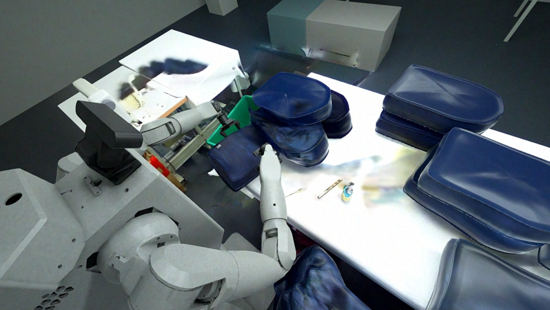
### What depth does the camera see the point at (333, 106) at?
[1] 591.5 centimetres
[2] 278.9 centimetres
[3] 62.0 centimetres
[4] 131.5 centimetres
4

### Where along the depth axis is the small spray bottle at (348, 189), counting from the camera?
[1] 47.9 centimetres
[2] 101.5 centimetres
2

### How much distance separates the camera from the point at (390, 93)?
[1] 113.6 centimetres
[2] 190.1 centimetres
1

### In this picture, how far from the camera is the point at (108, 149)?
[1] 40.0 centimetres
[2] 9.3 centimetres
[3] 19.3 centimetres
1

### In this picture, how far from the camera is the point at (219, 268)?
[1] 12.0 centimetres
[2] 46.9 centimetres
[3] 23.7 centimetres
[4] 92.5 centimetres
2

